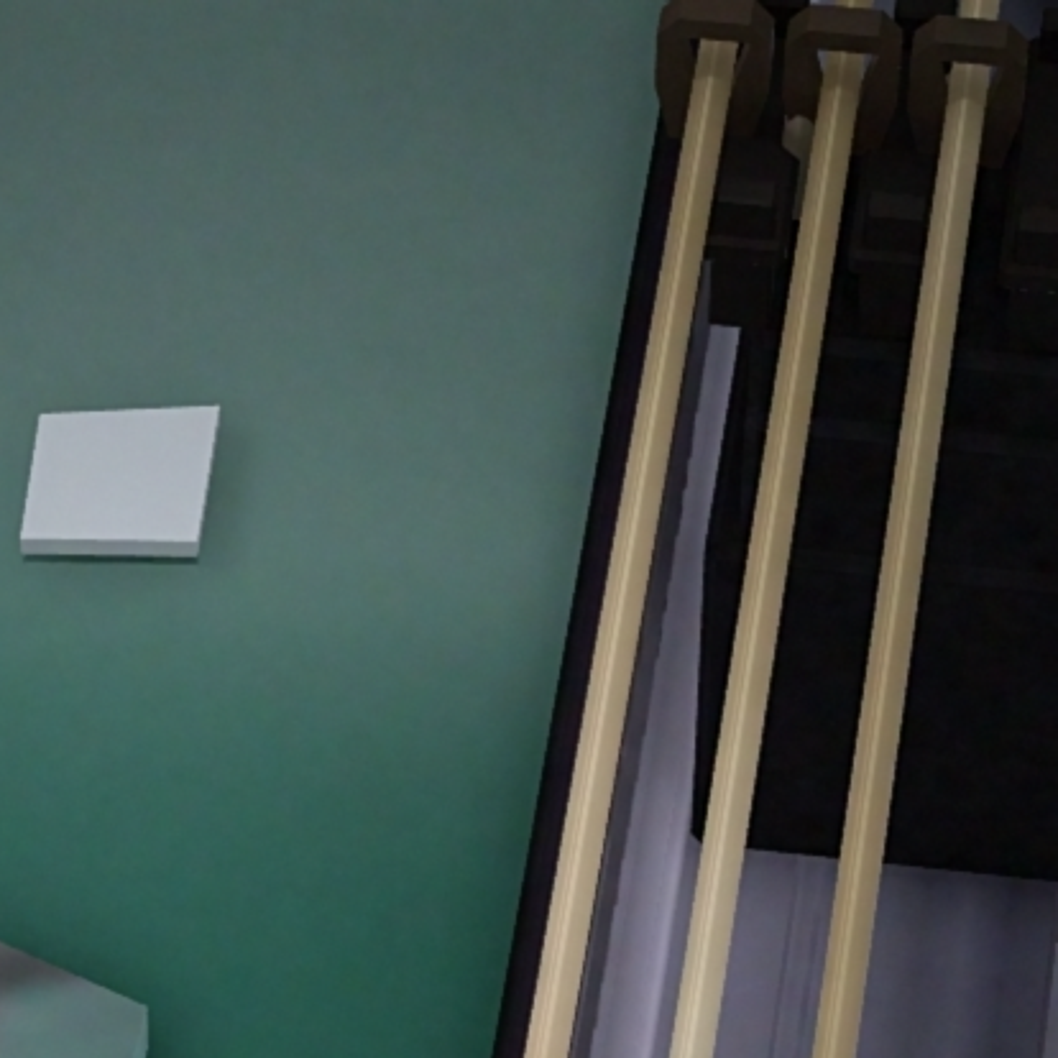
Question: I need the width of the flat white square.
Answer: around 15 mm

Question: What's the range from the camera to the flat white square?
Answer: around 640 mm

Question: From where this photo was taken, how far away is the thin yellow rod @ x=760, y=645?
Answer: around 530 mm

